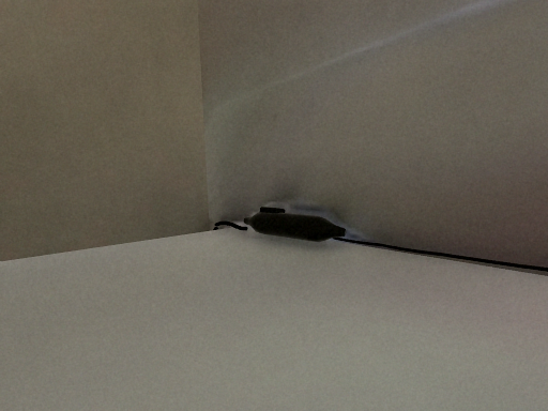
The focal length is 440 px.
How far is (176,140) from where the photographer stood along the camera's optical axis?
357 millimetres

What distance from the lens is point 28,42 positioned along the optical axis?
0.940ft

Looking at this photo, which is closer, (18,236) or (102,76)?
(18,236)

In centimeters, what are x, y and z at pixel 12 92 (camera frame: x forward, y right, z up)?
(28.3, -16.9, 7.3)

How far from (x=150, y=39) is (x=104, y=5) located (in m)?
0.038

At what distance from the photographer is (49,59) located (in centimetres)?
29.5

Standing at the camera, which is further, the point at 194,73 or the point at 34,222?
the point at 194,73

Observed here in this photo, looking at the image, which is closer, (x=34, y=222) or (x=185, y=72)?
(x=34, y=222)

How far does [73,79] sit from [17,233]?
11.2 cm

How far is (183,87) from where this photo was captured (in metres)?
0.358

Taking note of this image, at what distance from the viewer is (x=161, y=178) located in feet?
1.151

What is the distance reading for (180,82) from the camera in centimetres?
35.6

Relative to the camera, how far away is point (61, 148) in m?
0.303

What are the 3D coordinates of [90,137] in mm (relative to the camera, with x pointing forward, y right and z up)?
(315, -132, 49)

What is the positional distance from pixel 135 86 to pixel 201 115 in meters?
0.060

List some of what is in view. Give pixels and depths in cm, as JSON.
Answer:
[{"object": "black inline cord switch", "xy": [314, 232], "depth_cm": 26.9}]

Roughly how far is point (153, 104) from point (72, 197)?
0.310ft

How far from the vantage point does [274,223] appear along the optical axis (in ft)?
0.955
